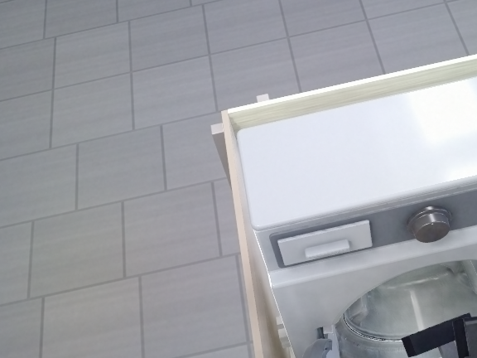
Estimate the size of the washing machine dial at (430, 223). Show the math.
Real span ≈ 4.8 cm
Edges: (409, 231), (451, 217)
Span in the image = √((451 - 409)² + (231 - 217)²) = 44 px
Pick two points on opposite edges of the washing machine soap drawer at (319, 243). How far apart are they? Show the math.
Real span ≈ 10.1 cm
Edges: (280, 252), (370, 232)
Span in the image = √((370 - 280)² + (252 - 232)²) = 92 px
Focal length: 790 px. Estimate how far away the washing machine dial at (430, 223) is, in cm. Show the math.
Distance = focal length · real span / span in the image = 790 · 4.8 / 44 = 86.2 cm
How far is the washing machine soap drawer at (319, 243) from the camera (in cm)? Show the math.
Distance = focal length · real span / span in the image = 790 · 10.1 / 92 = 86.7 cm
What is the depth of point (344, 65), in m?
2.867
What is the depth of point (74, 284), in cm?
244.9
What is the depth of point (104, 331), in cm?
233.2
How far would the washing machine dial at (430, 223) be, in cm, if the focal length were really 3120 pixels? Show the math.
Distance = focal length · real span / span in the image = 3120 · 4.8 / 44 = 340.4 cm
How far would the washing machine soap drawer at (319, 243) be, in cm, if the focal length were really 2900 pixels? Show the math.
Distance = focal length · real span / span in the image = 2900 · 10.1 / 92 = 318.4 cm
